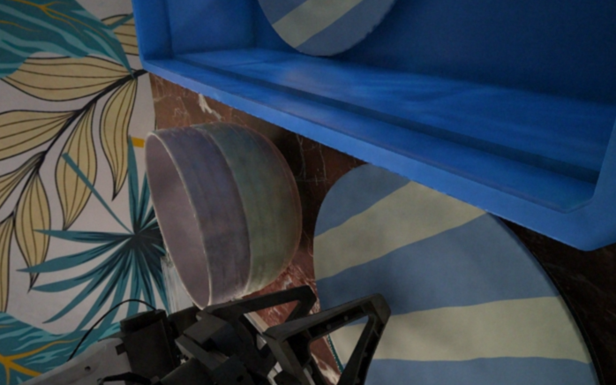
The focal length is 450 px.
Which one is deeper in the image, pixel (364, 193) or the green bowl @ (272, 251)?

The green bowl @ (272, 251), I'd say.

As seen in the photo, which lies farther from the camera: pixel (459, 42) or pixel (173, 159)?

Pixel (173, 159) lies farther out.

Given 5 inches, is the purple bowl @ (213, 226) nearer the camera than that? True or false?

False

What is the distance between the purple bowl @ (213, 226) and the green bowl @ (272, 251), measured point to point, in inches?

~2 inches

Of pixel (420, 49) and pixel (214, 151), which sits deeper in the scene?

Pixel (214, 151) is farther.

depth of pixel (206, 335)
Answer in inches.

The camera is 10 inches from pixel (206, 335).

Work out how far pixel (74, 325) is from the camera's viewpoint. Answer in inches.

That's 33 inches.

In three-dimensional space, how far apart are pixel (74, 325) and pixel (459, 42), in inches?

Close to 34 inches.

